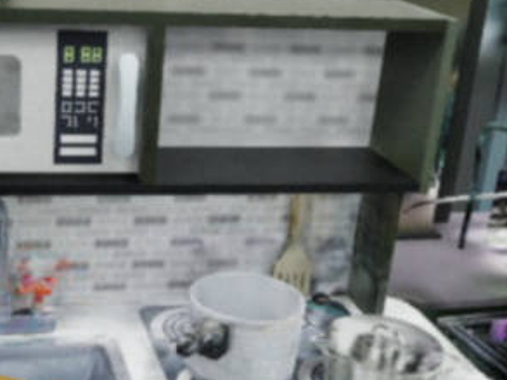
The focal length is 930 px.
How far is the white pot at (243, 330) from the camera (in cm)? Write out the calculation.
Physical size ≈ 11.6 cm
Edge pixels: (187, 322), (299, 344)
Size in the image = sqrt((299 - 187)^2 + (344 - 322)^2) = 114 px
Depth = focal length * physical size / size in the image = 930 * 11.6 / 114 = 94.6 cm
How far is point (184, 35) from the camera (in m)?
1.021
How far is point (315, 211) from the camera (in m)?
1.132
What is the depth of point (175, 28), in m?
1.016
